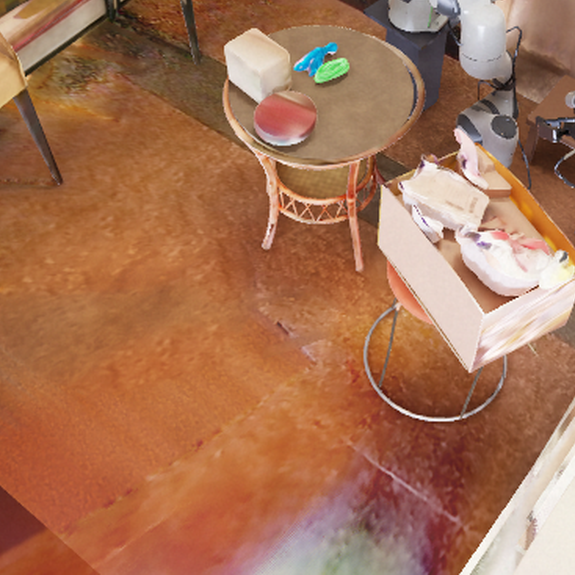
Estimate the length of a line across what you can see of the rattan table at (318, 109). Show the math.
Physical size ≈ 65.5 cm
Opposite edges: (268, 248), (348, 28)
Size in pixels = √((348 - 268)² + (248 - 28)²) = 234 px
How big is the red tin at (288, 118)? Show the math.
Physical size ≈ 14.4 cm
Opposite edges: (254, 118), (316, 118)
Size in pixels = 316 - 254 = 62 px
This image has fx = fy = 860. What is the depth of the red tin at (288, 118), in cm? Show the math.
Distance = focal length × physical size / size in pixels = 860 × 14.4 / 62 = 199.7 cm
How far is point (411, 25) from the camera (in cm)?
244.0
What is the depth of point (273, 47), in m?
2.004
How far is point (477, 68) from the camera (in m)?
2.065
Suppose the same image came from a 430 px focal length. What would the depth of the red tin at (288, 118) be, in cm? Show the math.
Distance = focal length × physical size / size in pixels = 430 × 14.4 / 62 = 99.9 cm
